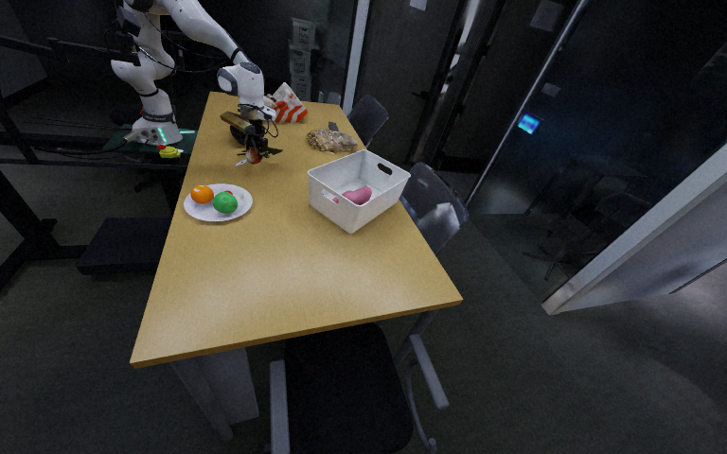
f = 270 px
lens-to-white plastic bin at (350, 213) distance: 0.950 m
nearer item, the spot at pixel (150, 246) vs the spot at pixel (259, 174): the spot at pixel (259, 174)
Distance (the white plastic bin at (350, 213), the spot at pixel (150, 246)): 1.615 m
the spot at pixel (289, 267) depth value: 0.857 m
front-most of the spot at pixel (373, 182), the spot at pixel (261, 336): the spot at pixel (261, 336)
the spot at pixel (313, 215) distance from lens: 1.071 m
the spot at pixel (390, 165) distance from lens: 1.194 m
